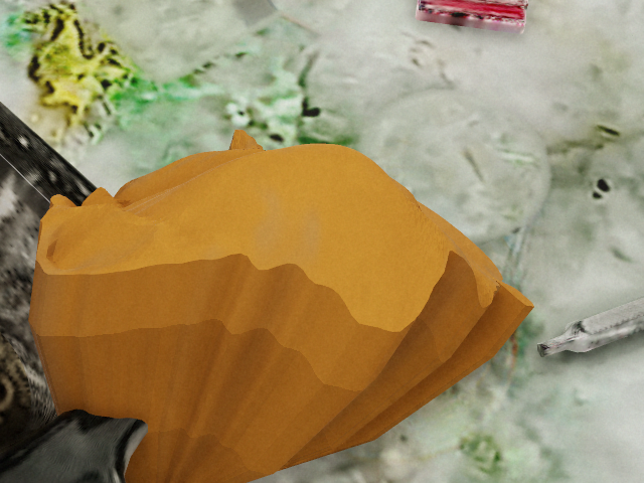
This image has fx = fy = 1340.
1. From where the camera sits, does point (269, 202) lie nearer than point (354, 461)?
Yes.
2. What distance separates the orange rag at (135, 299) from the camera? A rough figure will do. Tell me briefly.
Approximately 12 in.
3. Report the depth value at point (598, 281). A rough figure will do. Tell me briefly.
Close to 16 in.
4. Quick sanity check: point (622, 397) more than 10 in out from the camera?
Yes.
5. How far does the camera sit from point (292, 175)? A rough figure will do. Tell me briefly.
12 in or so.
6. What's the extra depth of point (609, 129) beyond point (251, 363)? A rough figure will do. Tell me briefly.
Around 6 in, I think.
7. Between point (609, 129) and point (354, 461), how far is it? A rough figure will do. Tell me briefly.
Around 6 in.
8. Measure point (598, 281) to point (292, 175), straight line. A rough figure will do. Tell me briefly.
approx 6 in
